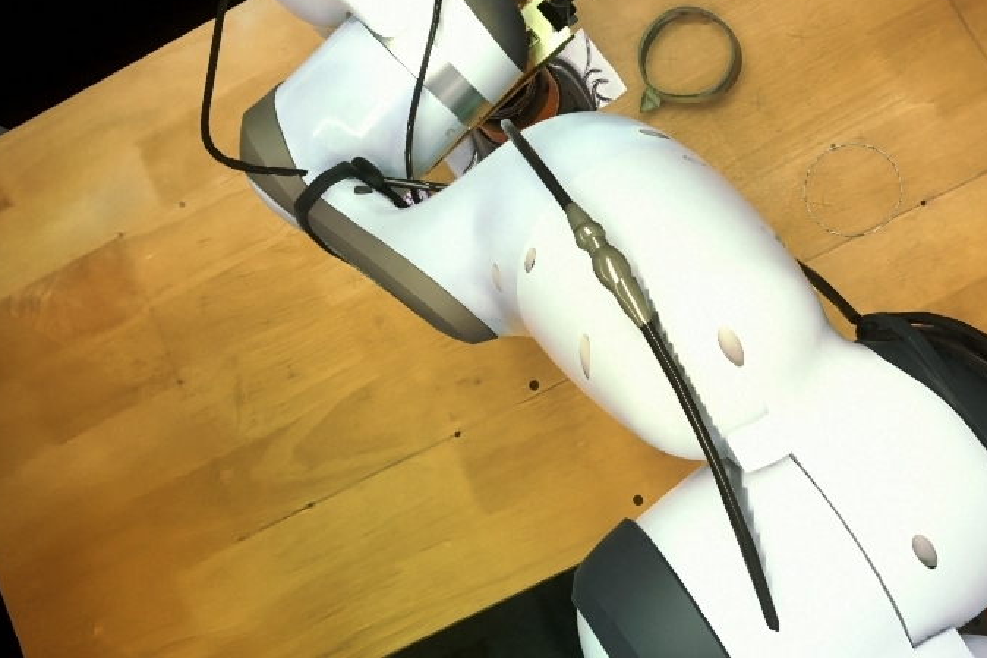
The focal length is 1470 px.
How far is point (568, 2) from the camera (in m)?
0.946
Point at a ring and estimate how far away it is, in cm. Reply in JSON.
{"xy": [724, 88], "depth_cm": 123.9}
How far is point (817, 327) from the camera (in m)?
0.575
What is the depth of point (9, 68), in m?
1.798
